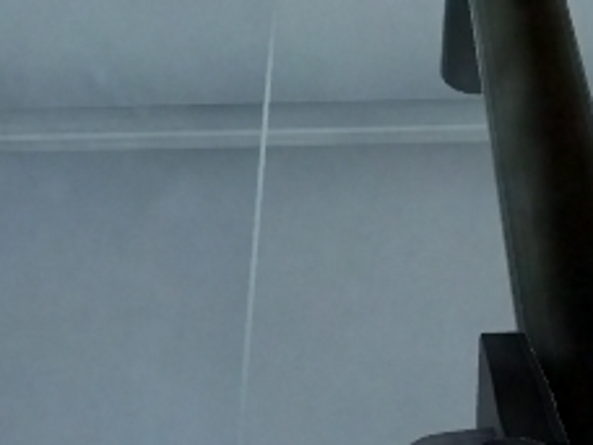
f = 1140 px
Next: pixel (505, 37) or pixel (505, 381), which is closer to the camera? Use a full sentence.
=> Of pixel (505, 37) and pixel (505, 381), the camera is closer to pixel (505, 381).
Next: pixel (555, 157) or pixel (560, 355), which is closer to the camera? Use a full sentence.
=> Of pixel (555, 157) and pixel (560, 355), the camera is closer to pixel (560, 355).
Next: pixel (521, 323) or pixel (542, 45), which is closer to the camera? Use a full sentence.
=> Of pixel (521, 323) and pixel (542, 45), the camera is closer to pixel (521, 323).
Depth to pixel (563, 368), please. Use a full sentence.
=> The scene depth at pixel (563, 368) is 153 mm.
